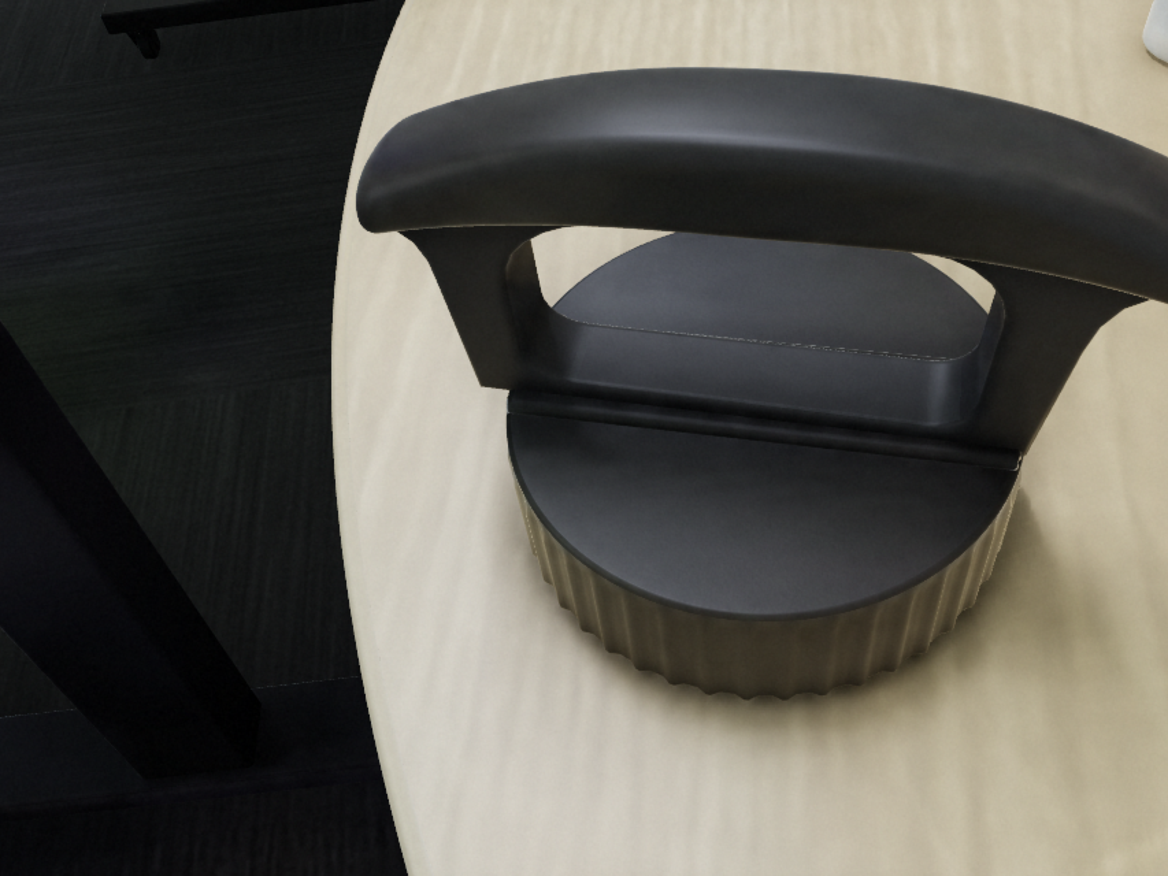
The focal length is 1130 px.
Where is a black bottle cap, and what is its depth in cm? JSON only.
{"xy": [715, 398], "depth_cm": 14.5}
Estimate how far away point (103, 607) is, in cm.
62.6
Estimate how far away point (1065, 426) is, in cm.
16.6
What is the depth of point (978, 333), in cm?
15.2
